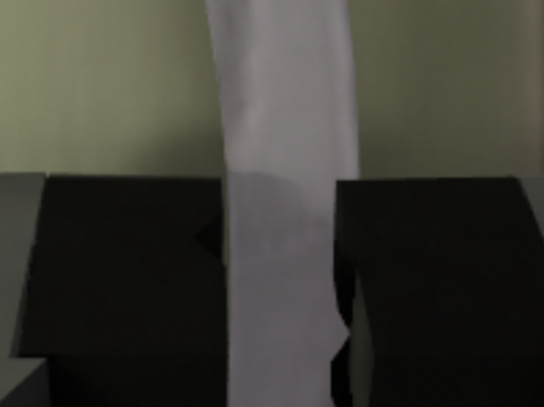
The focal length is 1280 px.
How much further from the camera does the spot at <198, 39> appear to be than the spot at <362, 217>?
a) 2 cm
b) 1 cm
a
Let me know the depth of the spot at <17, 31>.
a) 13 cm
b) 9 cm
b
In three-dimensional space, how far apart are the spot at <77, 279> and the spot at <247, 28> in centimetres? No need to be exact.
2 cm
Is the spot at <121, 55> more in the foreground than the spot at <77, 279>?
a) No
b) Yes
a
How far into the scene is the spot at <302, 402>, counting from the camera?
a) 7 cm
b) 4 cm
a
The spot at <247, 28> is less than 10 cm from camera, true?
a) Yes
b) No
a
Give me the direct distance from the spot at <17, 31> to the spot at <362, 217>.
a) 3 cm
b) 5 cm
a
